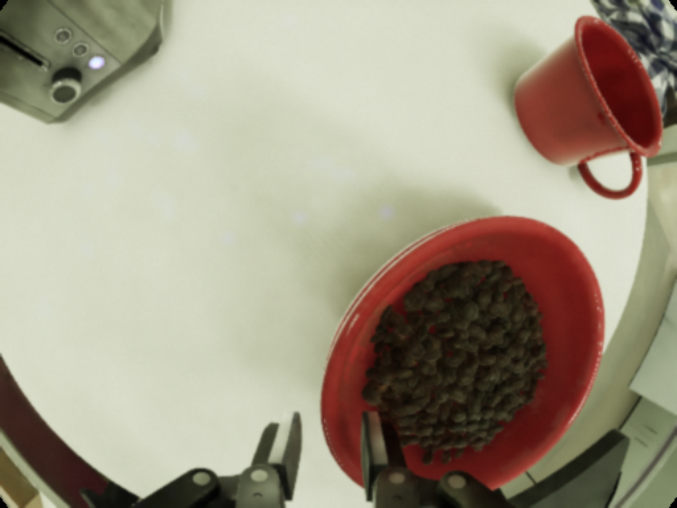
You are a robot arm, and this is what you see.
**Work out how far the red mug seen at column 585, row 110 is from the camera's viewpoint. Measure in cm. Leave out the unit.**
10.1

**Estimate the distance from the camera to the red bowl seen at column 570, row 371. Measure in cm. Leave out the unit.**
12.7

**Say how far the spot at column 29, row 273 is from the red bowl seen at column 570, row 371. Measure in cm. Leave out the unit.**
46.2

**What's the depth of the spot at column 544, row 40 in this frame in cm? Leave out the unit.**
15.7

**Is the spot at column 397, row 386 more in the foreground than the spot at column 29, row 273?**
Yes

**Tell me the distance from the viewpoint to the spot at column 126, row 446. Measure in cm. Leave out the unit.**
18.3

